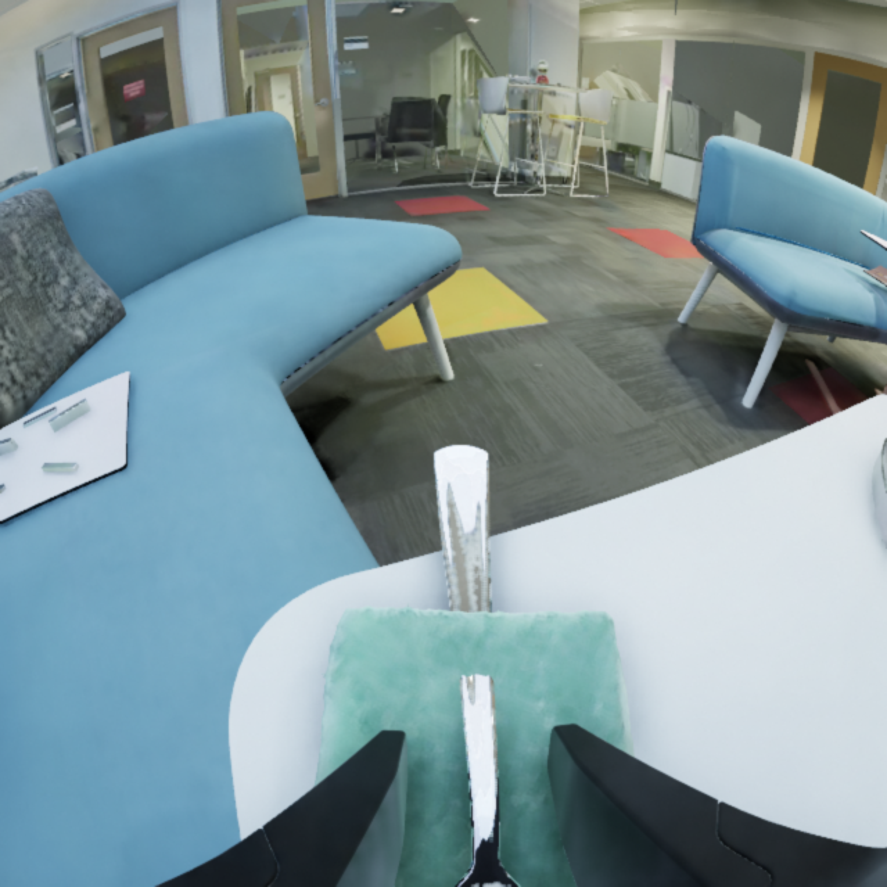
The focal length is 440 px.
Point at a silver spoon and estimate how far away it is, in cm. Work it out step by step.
Position in the image: (471, 489)
Edges: (440, 529), (489, 528)
Apparent span = √((489 - 440)² + (529 - 528)²) = 49 px
Real span ≈ 1.3 cm
Depth = focal length · real span / apparent span = 440 · 1.3 / 49 = 11.7 cm
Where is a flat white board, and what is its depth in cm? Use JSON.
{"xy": [46, 451], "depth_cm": 37.5}
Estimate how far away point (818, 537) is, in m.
0.12
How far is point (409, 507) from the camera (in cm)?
92.5
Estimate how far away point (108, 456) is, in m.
0.37
